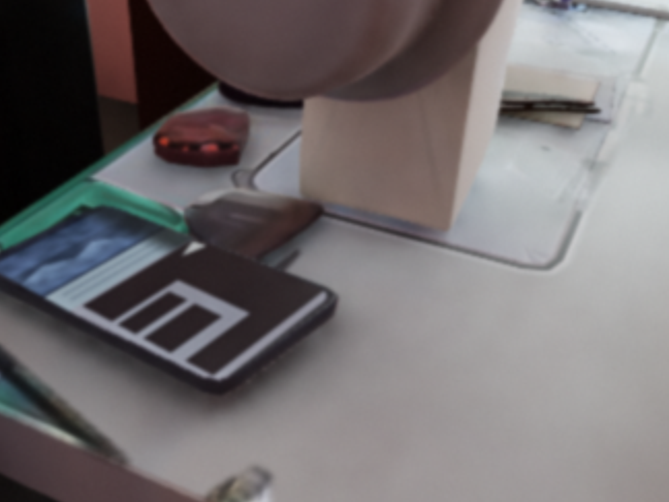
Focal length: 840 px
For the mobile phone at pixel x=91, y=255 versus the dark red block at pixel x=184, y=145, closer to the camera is the mobile phone.
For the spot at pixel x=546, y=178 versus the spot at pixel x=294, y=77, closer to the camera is the spot at pixel x=294, y=77.
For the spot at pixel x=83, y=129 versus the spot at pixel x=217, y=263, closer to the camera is the spot at pixel x=217, y=263.
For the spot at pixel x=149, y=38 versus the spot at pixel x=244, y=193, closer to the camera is the spot at pixel x=244, y=193.
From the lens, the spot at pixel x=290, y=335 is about 0.344 m away.
